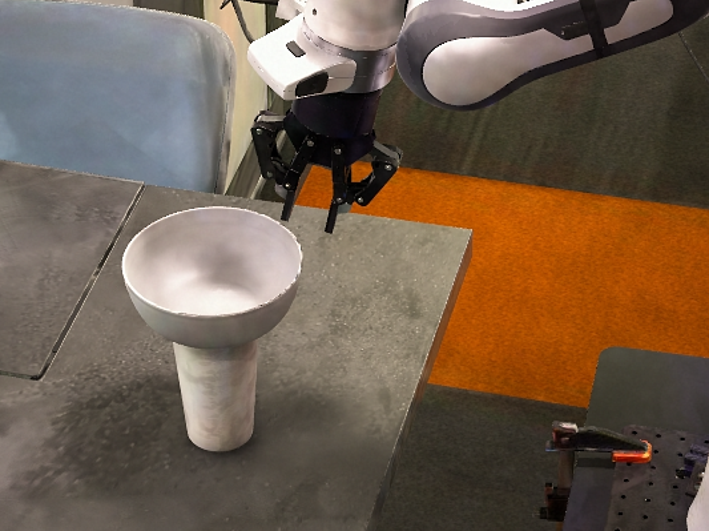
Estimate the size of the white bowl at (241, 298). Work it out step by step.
Real span ≈ 17.1 cm
Opposite edges: (124, 278), (300, 278)
Span in the image = 300 − 124 = 176 px
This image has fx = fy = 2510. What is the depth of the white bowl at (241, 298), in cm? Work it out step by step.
Depth = focal length × real span ÷ span in the image = 2510 × 17.1 ÷ 176 = 243.9 cm
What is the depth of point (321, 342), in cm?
260.6
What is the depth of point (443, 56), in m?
2.026
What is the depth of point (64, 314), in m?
2.649
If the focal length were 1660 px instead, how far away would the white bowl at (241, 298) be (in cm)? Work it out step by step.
Depth = focal length × real span ÷ span in the image = 1660 × 17.1 ÷ 176 = 161.3 cm
